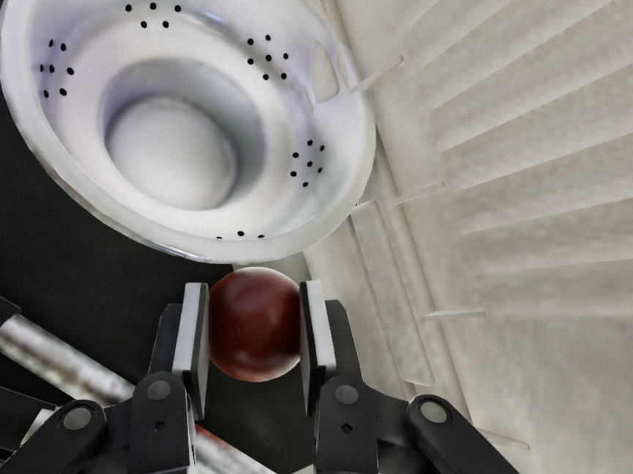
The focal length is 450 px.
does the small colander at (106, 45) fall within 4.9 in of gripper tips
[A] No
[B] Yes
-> B
